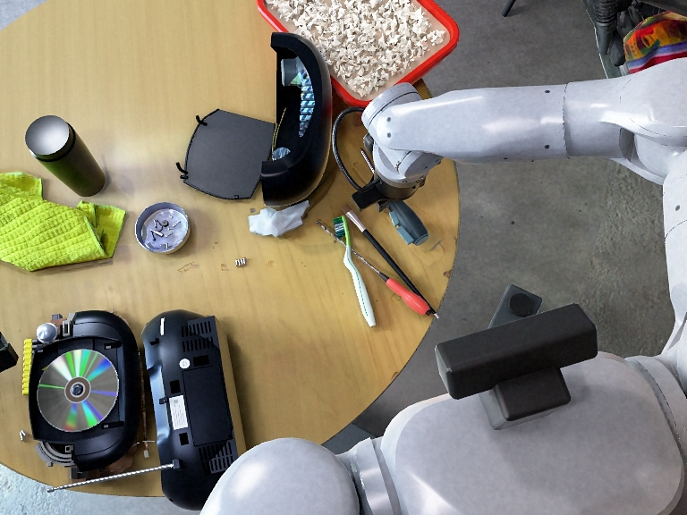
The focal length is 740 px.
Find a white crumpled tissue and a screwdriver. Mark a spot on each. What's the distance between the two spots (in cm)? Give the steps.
White crumpled tissue: pixel (269, 216), depth ~ 120.3 cm
Screwdriver: pixel (415, 225), depth ~ 111.9 cm
Difference in the image plane ~ 23.0 cm
Depth difference = 120.3 - 111.9 = 8.4 cm
Straight-line distance = sqrt(difference in the image plane**2 + depth difference**2) = sqrt(23.0**2 + 8.4**2) = 24.5 cm
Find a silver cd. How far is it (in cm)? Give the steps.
Location: (63, 375)
Edges: (47, 421), (108, 359)
Span in pixels = sqrt((108 - 47)**2 + (421 - 359)**2) = 87 px
Actual span ~ 12.0 cm
Distance from the camera = focal length * actual span / span in pixels = 740 * 12.0 / 87 = 102.1 cm
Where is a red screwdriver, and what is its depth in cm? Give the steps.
Location: (418, 305)
Edges: (350, 248), (430, 314)
Span in pixels = sqrt((430 - 350)**2 + (314 - 248)**2) = 104 px
Actual span ~ 16.6 cm
Distance from the camera = focal length * actual span / span in pixels = 740 * 16.6 / 104 = 118.1 cm
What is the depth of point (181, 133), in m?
1.28
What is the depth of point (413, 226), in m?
1.12
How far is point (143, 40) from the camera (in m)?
1.34
